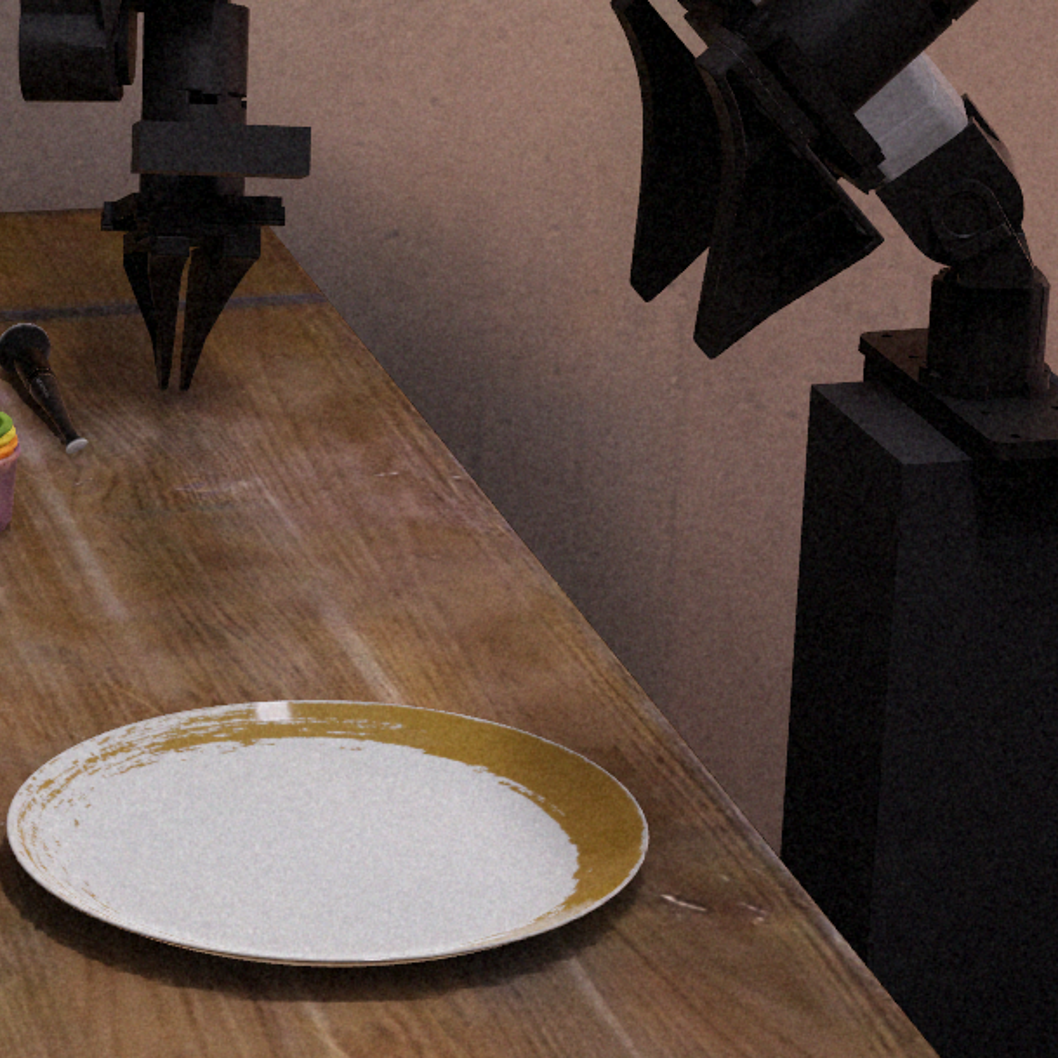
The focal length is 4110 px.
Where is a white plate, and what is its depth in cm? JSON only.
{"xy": [466, 845], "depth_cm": 169.9}
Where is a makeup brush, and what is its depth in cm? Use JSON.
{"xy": [26, 355], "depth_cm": 227.1}
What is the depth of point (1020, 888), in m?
2.268
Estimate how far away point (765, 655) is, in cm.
281.2
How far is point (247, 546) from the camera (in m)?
2.044
